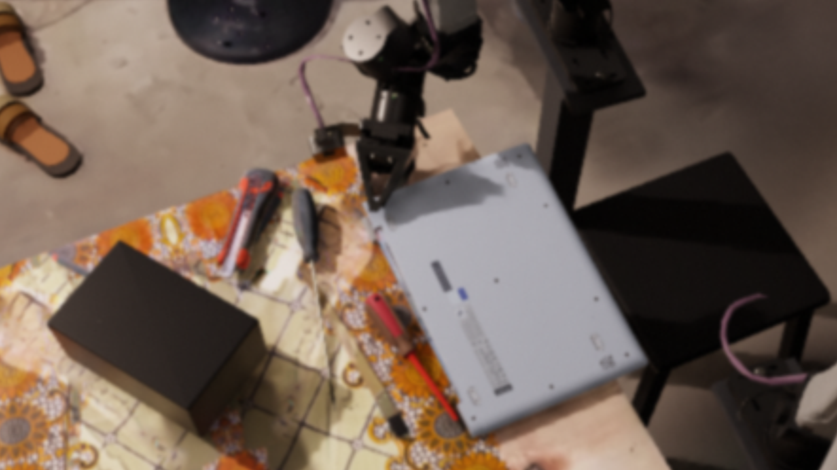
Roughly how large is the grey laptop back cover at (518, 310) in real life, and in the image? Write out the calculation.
Physical span ≈ 31.9 cm
Edge pixels: (451, 169), (561, 401)
Span in the image = sqrt((561 - 451)^2 + (401 - 169)^2) = 257 px
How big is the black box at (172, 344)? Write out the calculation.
Physical span ≈ 21.4 cm
Edge pixels: (78, 286), (242, 387)
Span in the image = sqrt((242 - 78)^2 + (387 - 286)^2) = 193 px
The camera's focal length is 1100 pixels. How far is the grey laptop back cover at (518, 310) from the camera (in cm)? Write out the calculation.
Depth = focal length * physical span / span in the image = 1100 * 31.9 / 257 = 136.5 cm
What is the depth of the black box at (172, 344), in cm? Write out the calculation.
Depth = focal length * physical span / span in the image = 1100 * 21.4 / 193 = 122.0 cm
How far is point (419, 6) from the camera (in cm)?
129.6
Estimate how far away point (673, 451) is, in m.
2.186
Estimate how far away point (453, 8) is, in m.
1.256
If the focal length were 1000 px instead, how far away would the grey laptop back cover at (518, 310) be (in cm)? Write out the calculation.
Depth = focal length * physical span / span in the image = 1000 * 31.9 / 257 = 124.1 cm
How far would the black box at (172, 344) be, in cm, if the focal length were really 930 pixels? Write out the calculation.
Depth = focal length * physical span / span in the image = 930 * 21.4 / 193 = 103.1 cm
